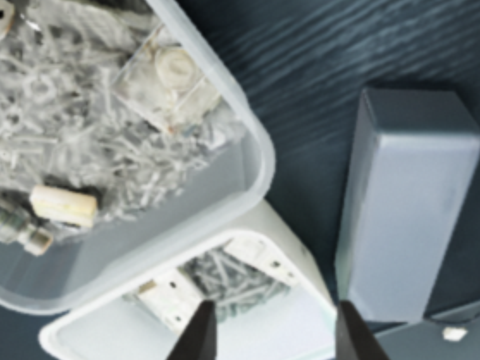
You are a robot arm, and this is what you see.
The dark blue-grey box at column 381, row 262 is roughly 2.4 inches across.
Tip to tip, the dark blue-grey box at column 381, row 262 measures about 5.2 inches.
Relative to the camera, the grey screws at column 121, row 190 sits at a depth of 10.0 inches.
